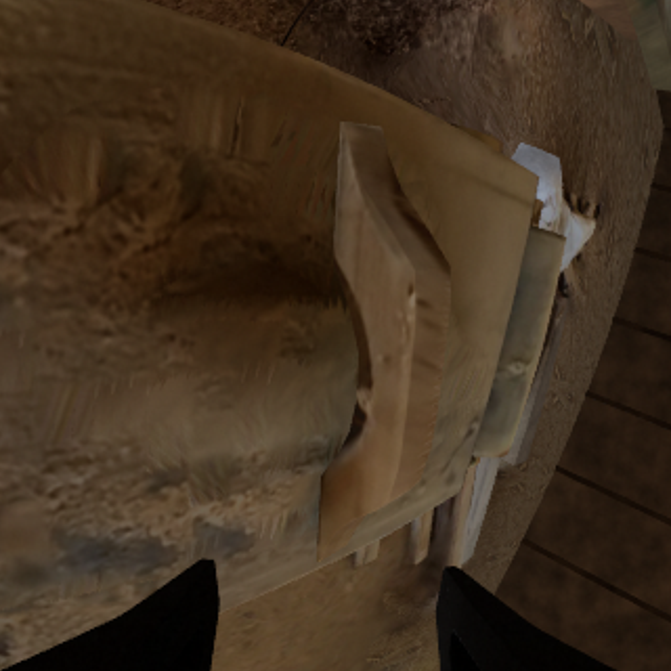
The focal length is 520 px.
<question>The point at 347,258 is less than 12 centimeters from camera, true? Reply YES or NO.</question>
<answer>NO.</answer>
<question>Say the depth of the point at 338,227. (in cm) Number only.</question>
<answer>17.3</answer>
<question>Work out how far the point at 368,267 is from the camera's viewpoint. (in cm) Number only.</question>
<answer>16.7</answer>
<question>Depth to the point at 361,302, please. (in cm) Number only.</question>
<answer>17.2</answer>
